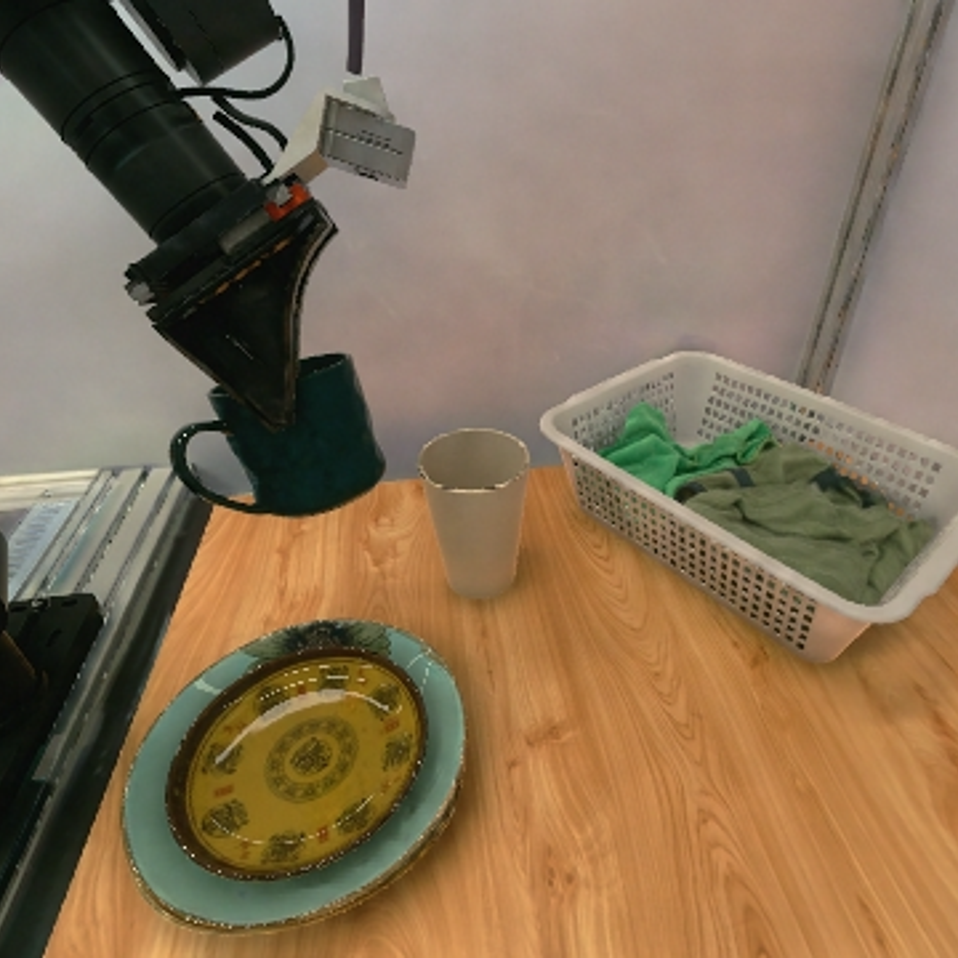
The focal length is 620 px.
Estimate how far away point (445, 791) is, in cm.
36.5
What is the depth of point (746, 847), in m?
0.38
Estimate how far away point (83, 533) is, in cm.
58.3
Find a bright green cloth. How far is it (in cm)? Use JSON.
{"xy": [642, 453], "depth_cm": 62.2}
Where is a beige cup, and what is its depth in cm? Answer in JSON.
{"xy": [488, 512], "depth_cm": 46.3}
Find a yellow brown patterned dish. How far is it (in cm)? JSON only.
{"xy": [240, 783], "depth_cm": 37.5}
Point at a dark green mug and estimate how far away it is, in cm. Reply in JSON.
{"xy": [339, 427], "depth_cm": 37.5}
